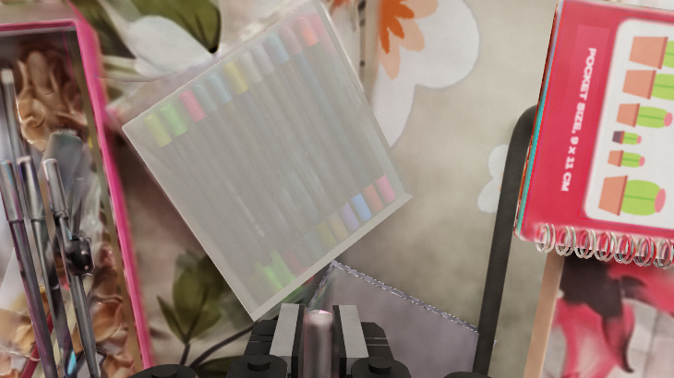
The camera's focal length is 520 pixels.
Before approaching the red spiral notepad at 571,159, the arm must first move 0.097 meters right and 0.048 meters up.
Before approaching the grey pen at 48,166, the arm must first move 0.175 meters left and 0.034 meters up.
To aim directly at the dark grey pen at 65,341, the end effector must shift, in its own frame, down.
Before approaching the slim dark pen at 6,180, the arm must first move 0.199 meters left and 0.026 meters up.
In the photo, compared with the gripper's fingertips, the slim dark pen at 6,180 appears higher.
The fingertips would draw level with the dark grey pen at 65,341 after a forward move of 0.199 meters.
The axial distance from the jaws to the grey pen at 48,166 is 0.196 meters.
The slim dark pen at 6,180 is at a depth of 0.333 meters.
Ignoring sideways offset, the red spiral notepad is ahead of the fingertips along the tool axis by 0.058 meters.
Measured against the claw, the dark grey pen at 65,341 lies left.
